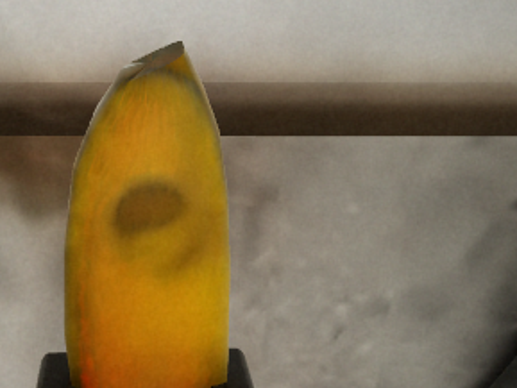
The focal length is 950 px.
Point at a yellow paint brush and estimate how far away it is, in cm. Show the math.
Position in the image: (140, 195)
Endpoints: (64, 261), (230, 261)
Span in the image = 230 - 64 = 166 px
Real span ≈ 2.3 cm
Distance = focal length × real span / span in the image = 950 × 2.3 / 166 = 13.2 cm
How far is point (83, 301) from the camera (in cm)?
13.2
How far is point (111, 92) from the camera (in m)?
0.123
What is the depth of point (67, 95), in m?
0.164
